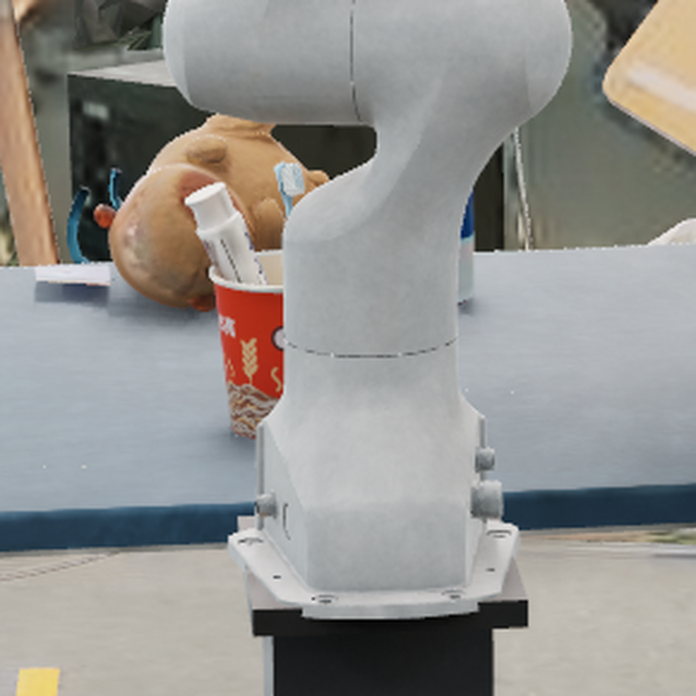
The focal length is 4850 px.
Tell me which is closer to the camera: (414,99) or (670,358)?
(414,99)

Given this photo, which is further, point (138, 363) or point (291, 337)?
point (138, 363)

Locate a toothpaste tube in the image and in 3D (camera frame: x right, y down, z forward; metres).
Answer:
(234, 260), at (-0.080, -0.061, 3.406)

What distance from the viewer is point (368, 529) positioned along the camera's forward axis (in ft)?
9.81

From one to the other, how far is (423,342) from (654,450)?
37.7 centimetres

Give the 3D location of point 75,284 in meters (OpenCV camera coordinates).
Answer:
(-0.217, -0.051, 3.868)

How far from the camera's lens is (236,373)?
11.195ft

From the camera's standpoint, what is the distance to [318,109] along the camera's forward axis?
9.903ft

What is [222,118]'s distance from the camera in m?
3.86

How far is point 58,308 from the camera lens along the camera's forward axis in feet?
12.46

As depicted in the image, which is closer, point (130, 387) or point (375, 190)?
point (375, 190)

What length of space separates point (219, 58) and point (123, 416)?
532 mm

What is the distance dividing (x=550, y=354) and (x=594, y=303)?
0.16 metres

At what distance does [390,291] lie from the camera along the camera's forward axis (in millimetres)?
3028

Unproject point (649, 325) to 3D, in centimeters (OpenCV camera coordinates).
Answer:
(23.1, -1.7, 372.0)

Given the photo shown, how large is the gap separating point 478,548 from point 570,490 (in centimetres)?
21.2

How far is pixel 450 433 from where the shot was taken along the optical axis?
3.04 meters

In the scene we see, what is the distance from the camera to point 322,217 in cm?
303.1
